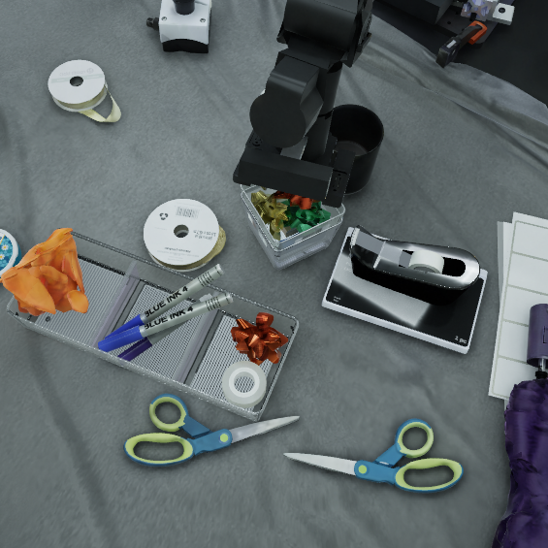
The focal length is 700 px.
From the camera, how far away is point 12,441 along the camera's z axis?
82.8 centimetres

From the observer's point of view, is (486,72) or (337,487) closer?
(337,487)

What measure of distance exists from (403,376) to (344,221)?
9.03 inches

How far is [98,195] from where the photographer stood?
976 millimetres

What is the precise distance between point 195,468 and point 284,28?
19.44 inches

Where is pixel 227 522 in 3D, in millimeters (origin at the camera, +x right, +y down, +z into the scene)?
(-53, 280, 797)

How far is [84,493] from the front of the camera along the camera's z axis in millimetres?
804

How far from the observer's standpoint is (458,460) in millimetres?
832

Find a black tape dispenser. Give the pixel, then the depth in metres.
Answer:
(382,264), 0.874 metres

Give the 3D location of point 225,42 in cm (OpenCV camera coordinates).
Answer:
(-7.6, -36.3, 110.2)

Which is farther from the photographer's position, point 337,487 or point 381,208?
point 381,208

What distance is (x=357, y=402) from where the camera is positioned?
858 mm

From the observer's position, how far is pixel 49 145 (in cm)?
101.2

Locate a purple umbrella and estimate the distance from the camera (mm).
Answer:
(532,417), 804 mm

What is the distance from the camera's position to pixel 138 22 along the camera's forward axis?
43.78 inches

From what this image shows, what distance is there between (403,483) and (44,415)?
431 mm

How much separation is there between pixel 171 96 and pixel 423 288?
480mm

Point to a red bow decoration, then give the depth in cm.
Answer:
[246,336], 85.1 cm

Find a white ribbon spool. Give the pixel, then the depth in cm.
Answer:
(161, 242), 92.3 cm

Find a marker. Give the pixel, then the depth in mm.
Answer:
(207, 279), 846 mm

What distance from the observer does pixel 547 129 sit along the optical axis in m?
1.026

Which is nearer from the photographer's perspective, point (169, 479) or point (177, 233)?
point (169, 479)
